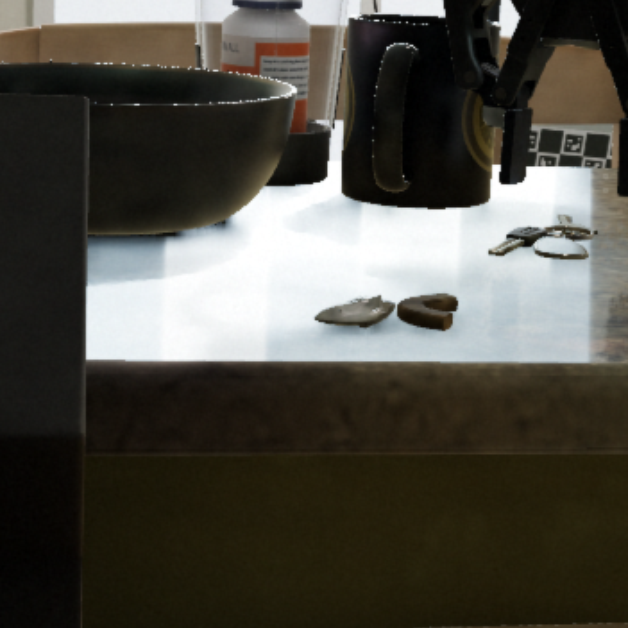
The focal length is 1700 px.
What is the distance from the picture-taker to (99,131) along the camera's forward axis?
2.432 feet

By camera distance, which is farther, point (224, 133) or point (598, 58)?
point (598, 58)

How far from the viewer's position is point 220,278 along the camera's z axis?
71.6cm

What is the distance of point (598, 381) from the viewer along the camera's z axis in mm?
596

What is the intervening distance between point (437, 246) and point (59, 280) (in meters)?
0.430

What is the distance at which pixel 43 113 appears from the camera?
0.429 meters

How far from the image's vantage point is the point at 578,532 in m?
0.644

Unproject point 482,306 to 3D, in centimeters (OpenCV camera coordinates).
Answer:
(6.8, -0.3, 68.3)

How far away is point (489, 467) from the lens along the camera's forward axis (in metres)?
0.634

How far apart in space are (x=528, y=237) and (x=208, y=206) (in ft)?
0.501

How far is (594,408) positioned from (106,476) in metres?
0.176

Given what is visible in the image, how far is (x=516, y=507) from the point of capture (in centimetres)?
63.9

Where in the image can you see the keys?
(548, 244)

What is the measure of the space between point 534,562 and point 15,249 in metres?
0.311

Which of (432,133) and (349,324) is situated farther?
(432,133)

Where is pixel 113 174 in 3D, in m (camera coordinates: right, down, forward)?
(-0.088, -0.061, 0.751)

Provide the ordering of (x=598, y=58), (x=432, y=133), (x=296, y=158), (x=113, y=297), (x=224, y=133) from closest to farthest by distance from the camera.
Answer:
1. (x=113, y=297)
2. (x=224, y=133)
3. (x=432, y=133)
4. (x=296, y=158)
5. (x=598, y=58)

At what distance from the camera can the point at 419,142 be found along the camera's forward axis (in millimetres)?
893
